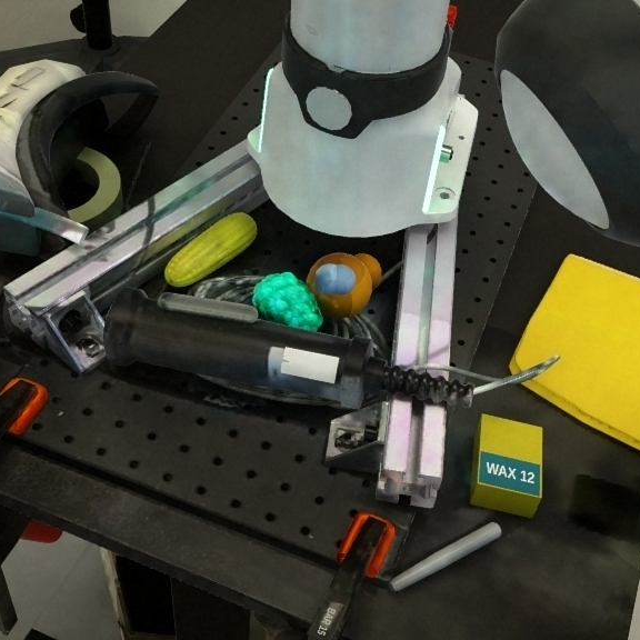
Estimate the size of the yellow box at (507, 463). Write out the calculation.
True size ~ 6.6 cm
Edge pixels: (504, 512), (511, 420)
Apparent size = sqrt((511 - 504)**2 + (512 - 420)**2) = 92 px
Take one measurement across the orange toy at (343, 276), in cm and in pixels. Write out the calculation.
True size ~ 5.0 cm
Edge pixels: (343, 253), (343, 317)
Apparent size = 317 - 253 = 64 px
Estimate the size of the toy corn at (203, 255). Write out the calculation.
True size ~ 9.0 cm
Edge pixels: (167, 281), (253, 220)
Apparent size = sqrt((253 - 167)**2 + (281 - 220)**2) = 105 px
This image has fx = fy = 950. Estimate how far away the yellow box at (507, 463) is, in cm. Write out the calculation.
Distance from the camera = focal length * true size / apparent size = 950 * 6.6 / 92 = 68.2 cm
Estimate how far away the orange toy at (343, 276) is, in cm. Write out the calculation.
Distance from the camera = focal length * true size / apparent size = 950 * 5.0 / 64 = 74.2 cm
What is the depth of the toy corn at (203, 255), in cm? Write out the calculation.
Distance from the camera = focal length * true size / apparent size = 950 * 9.0 / 105 = 81.4 cm
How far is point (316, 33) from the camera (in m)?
0.643
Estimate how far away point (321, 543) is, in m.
0.630
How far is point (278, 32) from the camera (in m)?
1.042
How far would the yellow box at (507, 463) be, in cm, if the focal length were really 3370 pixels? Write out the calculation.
Distance from the camera = focal length * true size / apparent size = 3370 * 6.6 / 92 = 241.8 cm
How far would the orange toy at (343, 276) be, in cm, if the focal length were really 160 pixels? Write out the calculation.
Distance from the camera = focal length * true size / apparent size = 160 * 5.0 / 64 = 12.5 cm
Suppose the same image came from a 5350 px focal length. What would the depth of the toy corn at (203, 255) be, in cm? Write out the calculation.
Distance from the camera = focal length * true size / apparent size = 5350 * 9.0 / 105 = 458.6 cm
